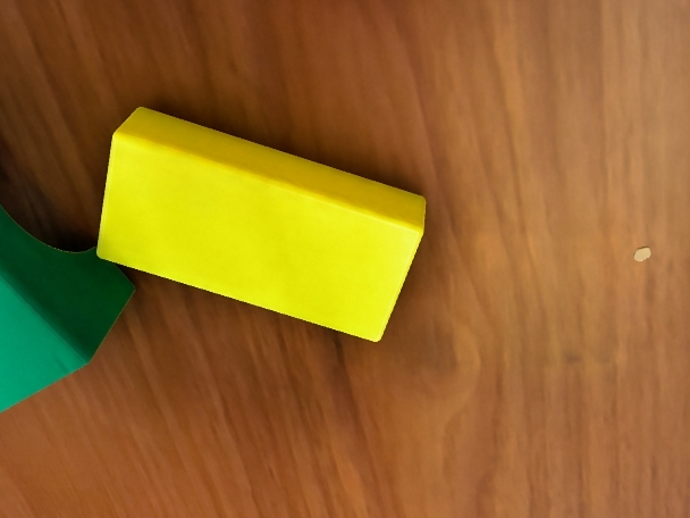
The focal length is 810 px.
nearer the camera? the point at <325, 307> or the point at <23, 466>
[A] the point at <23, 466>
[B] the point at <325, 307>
[B] the point at <325, 307>
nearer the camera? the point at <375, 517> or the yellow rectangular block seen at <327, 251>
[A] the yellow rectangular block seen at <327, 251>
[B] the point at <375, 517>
[A] the yellow rectangular block seen at <327, 251>
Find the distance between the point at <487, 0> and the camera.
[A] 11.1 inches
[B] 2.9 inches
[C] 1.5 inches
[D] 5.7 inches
[D] 5.7 inches
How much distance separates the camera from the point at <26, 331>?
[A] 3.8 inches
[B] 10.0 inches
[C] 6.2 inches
[C] 6.2 inches
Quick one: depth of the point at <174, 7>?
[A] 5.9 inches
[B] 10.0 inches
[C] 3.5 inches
[A] 5.9 inches
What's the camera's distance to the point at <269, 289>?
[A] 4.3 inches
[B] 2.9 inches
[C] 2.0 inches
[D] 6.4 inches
[D] 6.4 inches
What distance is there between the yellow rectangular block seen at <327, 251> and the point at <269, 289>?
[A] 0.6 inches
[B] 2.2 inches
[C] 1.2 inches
[A] 0.6 inches
